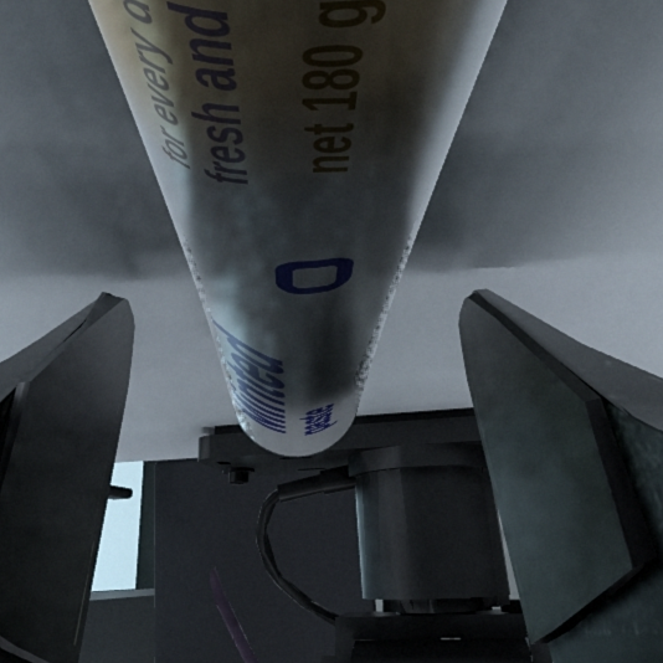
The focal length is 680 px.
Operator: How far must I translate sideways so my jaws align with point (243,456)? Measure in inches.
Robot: Maybe 0.8 inches to the left.
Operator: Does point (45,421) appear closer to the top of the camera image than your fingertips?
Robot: No.
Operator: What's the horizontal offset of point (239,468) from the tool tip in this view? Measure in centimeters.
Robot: Approximately 2.4 centimeters to the left.
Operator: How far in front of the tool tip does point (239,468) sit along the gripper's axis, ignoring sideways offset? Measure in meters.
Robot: Around 0.039 meters forward.
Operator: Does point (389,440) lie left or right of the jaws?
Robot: I'd say right.
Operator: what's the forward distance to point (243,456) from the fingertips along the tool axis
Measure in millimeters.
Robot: About 34 millimeters along the axis.
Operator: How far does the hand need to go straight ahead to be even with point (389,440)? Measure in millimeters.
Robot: Estimated 34 millimeters.
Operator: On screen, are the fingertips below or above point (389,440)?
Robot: The fingertips appear above point (389,440) in the photo.
